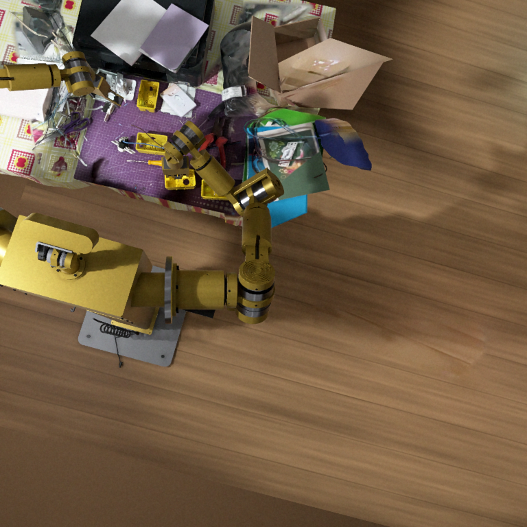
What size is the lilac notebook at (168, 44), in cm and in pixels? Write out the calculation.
True size ≈ 21.6 cm
Edges: (156, 62), (190, 13)
Apparent size = sqrt((190 - 156)^2 + (62 - 13)^2) = 60 px
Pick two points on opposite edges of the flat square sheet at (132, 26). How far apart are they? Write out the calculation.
True size ≈ 15.4 cm
Edges: (111, 10), (147, 37)
Apparent size = sqrt((147 - 111)^2 + (37 - 10)^2) = 45 px
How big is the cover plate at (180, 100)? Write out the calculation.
True size ≈ 12.0 cm
Edges: (167, 88), (189, 112)
Apparent size = sqrt((189 - 167)^2 + (112 - 88)^2) = 33 px
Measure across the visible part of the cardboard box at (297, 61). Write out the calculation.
True size ≈ 46.3 cm
Edges: (249, 60), (381, 64)
Apparent size = sqrt((381 - 249)^2 + (64 - 60)^2) = 132 px
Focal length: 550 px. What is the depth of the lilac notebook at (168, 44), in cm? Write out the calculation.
Distance = focal length * true size / apparent size = 550 * 21.6 / 60 = 198.0 cm
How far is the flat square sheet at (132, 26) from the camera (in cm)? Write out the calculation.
Distance = focal length * true size / apparent size = 550 * 15.4 / 45 = 188.2 cm
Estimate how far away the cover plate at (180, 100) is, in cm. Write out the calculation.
Distance = focal length * true size / apparent size = 550 * 12.0 / 33 = 200.0 cm
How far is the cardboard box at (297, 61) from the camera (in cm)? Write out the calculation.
Distance = focal length * true size / apparent size = 550 * 46.3 / 132 = 192.9 cm
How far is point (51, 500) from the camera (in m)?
2.433
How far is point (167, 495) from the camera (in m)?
2.487
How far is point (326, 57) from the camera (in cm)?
190.5
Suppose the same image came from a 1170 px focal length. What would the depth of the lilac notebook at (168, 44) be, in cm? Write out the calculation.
Distance = focal length * true size / apparent size = 1170 * 21.6 / 60 = 421.2 cm
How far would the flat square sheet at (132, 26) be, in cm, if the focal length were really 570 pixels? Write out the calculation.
Distance = focal length * true size / apparent size = 570 * 15.4 / 45 = 195.1 cm
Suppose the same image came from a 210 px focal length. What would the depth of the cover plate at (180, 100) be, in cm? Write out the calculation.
Distance = focal length * true size / apparent size = 210 * 12.0 / 33 = 76.4 cm
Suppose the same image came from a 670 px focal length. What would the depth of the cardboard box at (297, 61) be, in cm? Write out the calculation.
Distance = focal length * true size / apparent size = 670 * 46.3 / 132 = 235.0 cm
